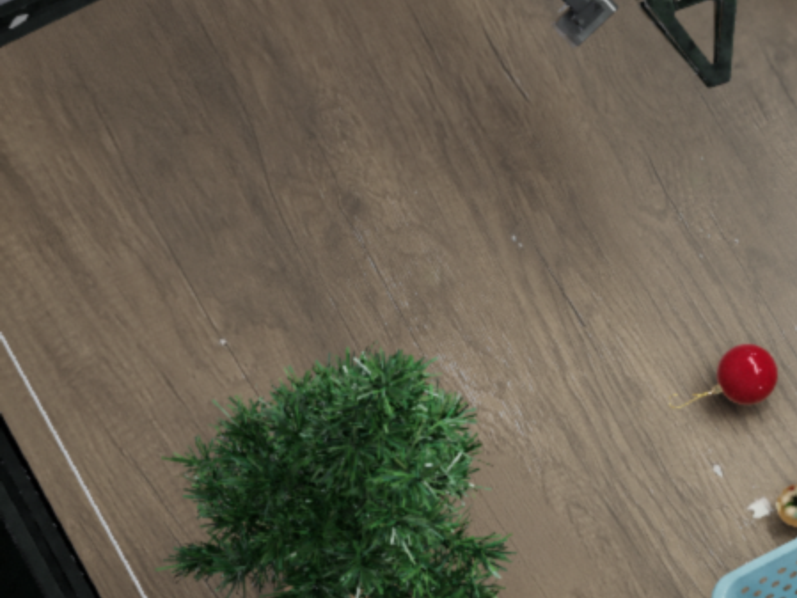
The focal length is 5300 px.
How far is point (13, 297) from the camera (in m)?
3.88
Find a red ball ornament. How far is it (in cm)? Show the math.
Pixel: (755, 380)
Opposite edges: (719, 364), (775, 386)
Apparent span = sqrt((775 - 719)^2 + (386 - 364)^2) = 60 px
Real span: about 4.4 cm
Distance = focal length * real span / apparent span = 5300 * 4.4 / 60 = 388.7 cm
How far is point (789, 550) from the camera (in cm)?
368.3
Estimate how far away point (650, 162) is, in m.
3.91
